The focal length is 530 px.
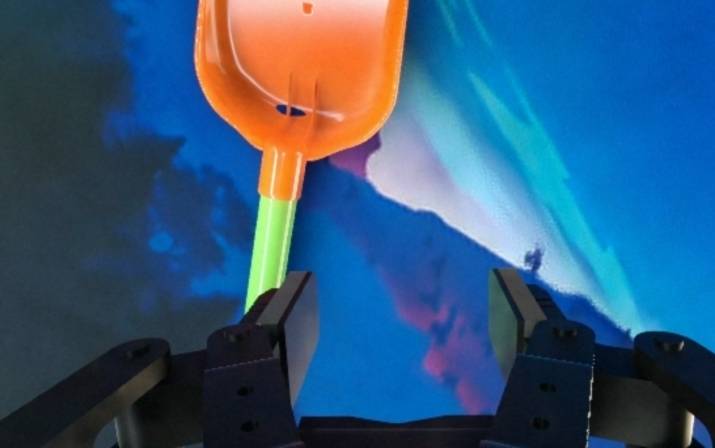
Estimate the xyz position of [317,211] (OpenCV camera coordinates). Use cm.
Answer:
(-2.2, -0.7, 30.8)

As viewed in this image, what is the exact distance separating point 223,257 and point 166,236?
0.035 metres

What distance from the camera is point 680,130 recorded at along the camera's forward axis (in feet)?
0.909

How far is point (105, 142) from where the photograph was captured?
308mm

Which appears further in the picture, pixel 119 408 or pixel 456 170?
pixel 456 170

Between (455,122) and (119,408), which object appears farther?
(455,122)

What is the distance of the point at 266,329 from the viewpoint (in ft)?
0.374

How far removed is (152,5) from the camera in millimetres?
286

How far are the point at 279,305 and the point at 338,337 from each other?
20.5cm

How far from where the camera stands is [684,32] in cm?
26.4

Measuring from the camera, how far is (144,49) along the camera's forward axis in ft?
0.959

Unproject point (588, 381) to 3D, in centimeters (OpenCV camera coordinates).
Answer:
(3.5, 2.4, 7.9)

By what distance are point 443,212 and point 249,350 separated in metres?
0.210

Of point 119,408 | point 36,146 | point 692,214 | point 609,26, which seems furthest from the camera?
point 36,146

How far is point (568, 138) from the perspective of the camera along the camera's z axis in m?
0.284

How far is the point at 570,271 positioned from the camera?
0.303 metres

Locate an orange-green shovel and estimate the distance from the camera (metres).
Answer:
(296, 11), 0.258 metres

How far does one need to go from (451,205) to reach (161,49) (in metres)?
0.179
